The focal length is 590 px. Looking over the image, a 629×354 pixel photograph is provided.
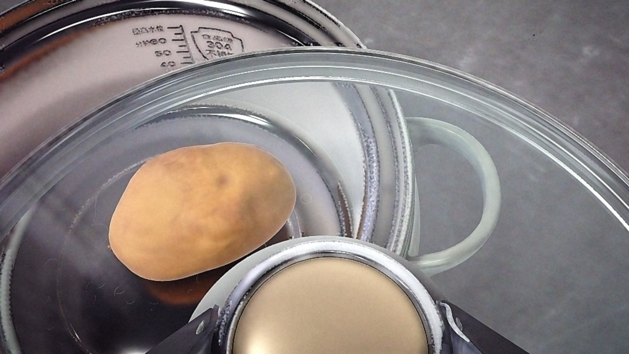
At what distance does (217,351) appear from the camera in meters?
0.110

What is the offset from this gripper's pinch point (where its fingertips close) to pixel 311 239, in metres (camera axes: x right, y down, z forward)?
(-0.004, -0.017, 0.016)

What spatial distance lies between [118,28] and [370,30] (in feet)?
0.669

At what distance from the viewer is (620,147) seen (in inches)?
15.05

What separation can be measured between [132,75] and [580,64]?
302 millimetres

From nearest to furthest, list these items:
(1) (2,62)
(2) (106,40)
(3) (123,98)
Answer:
(3) (123,98) → (1) (2,62) → (2) (106,40)

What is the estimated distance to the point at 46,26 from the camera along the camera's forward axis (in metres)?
0.297

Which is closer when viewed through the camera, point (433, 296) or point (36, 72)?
point (433, 296)

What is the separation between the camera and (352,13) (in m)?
0.458

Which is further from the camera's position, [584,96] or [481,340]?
[584,96]

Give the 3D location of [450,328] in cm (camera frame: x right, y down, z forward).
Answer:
(2.6, 2.9, 11.4)

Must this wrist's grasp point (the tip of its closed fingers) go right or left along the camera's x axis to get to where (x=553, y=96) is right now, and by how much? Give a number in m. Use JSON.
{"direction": "right", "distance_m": 0.160}

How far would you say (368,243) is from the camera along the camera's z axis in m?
0.150

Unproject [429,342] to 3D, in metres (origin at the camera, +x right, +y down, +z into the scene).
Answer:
(0.022, 0.031, 0.112)

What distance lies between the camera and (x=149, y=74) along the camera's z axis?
33.9cm

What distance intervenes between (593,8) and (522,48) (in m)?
0.068

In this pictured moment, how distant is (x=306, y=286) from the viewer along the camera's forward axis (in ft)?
0.375

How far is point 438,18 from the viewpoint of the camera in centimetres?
44.9

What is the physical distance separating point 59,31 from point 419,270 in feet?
0.775

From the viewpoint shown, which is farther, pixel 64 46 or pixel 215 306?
pixel 64 46

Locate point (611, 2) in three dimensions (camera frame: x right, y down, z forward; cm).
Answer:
(22.2, -13.1, 44.4)

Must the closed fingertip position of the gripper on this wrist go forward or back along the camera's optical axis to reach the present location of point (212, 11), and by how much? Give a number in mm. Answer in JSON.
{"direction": "forward", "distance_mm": 165}

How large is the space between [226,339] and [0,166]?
25.4cm

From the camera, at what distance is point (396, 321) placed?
0.365 ft

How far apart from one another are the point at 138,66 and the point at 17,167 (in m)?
0.158

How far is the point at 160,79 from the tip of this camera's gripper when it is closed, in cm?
11.0

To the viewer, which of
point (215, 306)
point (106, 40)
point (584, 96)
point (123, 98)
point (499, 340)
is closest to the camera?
point (499, 340)
